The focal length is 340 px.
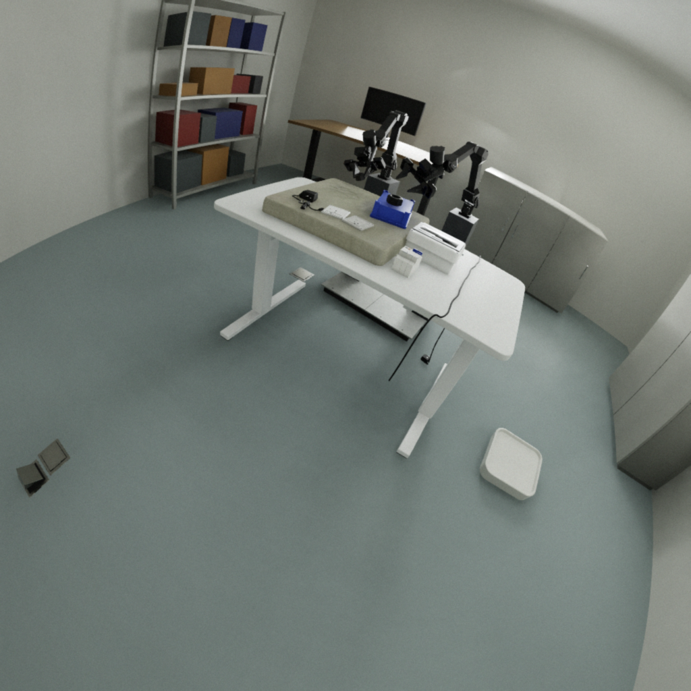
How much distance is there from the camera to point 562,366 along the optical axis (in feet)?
7.115

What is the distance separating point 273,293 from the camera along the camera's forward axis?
1.958 meters

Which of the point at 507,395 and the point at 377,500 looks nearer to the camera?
the point at 377,500

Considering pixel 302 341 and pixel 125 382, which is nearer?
pixel 125 382

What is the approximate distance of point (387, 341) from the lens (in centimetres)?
189.0

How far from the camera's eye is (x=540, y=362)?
6.957 feet

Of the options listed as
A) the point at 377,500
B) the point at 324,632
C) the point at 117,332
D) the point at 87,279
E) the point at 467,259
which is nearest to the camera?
the point at 324,632

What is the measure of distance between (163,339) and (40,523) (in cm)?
102.7

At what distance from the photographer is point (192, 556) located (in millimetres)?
902

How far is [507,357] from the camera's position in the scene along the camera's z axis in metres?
0.922

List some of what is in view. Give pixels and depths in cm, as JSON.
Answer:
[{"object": "white distribution box", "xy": [432, 241], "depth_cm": 111.8}, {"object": "white circuit breaker", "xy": [406, 268], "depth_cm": 105.6}, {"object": "blue container", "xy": [400, 220], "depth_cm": 120.1}]

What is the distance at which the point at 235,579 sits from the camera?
2.913 feet

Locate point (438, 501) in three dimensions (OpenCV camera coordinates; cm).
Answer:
(38.0, 63.5, 126.1)

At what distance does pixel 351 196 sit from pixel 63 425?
1551mm

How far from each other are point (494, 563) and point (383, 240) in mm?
1307

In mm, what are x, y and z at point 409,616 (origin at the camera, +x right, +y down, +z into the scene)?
(221, 929, 905)

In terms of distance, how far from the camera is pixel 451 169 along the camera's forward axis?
1.237 meters

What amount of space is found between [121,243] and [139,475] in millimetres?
1743
